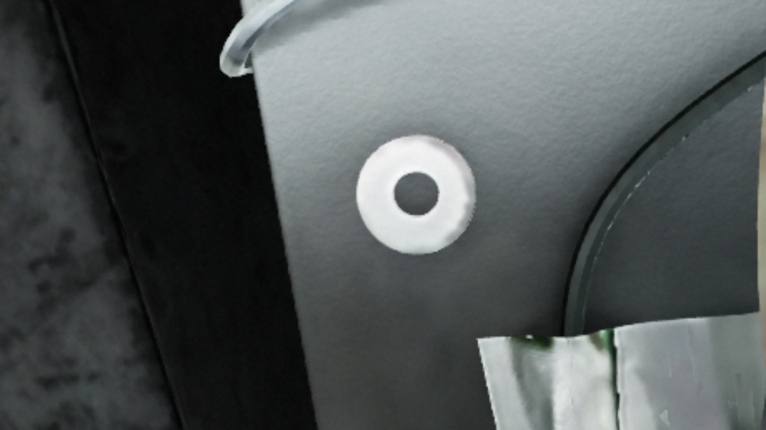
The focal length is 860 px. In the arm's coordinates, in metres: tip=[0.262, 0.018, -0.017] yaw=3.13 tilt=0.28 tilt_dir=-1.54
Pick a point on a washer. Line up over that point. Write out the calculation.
Washer: at (452, 212)
Spot straight below the gripper: (404, 246)
Offset right in the picture ≈ 0.009 m
Offset up in the picture ≈ 0.006 m
Picture right, in the arm's axes = (cos(yaw), sin(yaw)) = (cos(3.13), sin(3.13)) = (-1.000, 0.012)
Picture up, in the arm's axes = (-sin(yaw), cos(yaw)) = (-0.012, -1.000)
Move = offset right × picture right + offset up × picture up = 0.009 × (-1.000, 0.012) + 0.006 × (-0.012, -1.000) = (-0.009, -0.006) m
Target = tip + move = (0.262, 0.018) + (-0.009, -0.006) = (0.253, 0.012) m
Distance to move = √((-0.009)² + (-0.006)²) = 0.011 m
Lined up before the move (within 0.02 m)? 0.011 < 0.02, so yes
